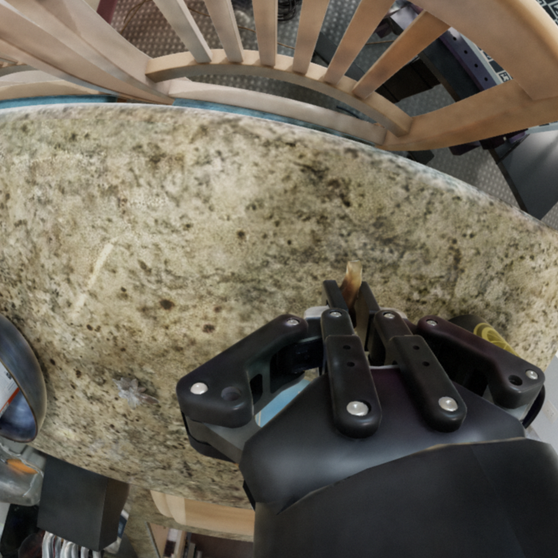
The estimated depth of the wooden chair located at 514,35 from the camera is 0.12 m.
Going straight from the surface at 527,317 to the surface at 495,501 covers 0.33 m.
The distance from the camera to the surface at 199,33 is 0.30 m.
